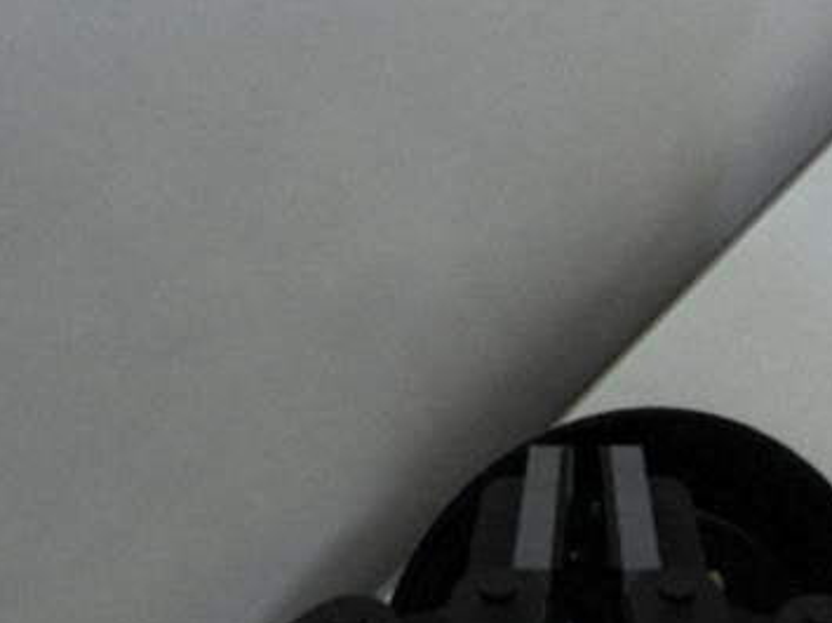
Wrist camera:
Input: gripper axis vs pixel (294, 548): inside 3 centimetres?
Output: no
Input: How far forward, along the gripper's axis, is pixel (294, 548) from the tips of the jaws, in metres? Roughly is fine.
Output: 0.05 metres
